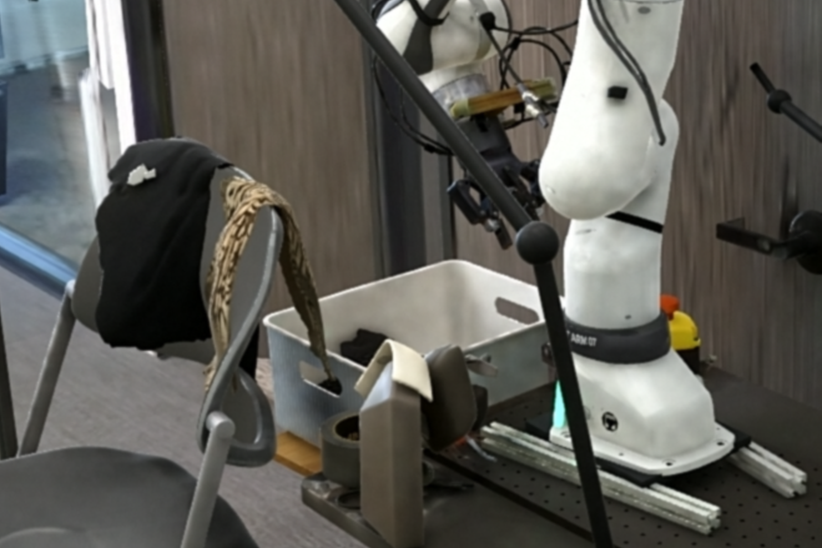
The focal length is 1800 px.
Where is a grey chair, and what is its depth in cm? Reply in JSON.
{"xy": [104, 513], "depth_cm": 227.5}
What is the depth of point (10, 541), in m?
2.22
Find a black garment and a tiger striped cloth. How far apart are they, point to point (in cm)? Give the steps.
Black garment: pixel (147, 262), depth ~ 220.9 cm
Tiger striped cloth: pixel (235, 197), depth ~ 216.4 cm
Gap across the image ~ 13.6 cm
Depth gap = 220.9 - 216.4 = 4.5 cm
Total distance = sqrt(gap across the image**2 + depth gap**2) = sqrt(13.6**2 + 4.5**2) = 14.3 cm
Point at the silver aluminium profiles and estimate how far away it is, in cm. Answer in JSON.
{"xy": [660, 497], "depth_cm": 197.6}
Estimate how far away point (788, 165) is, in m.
2.46
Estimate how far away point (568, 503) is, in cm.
202.5
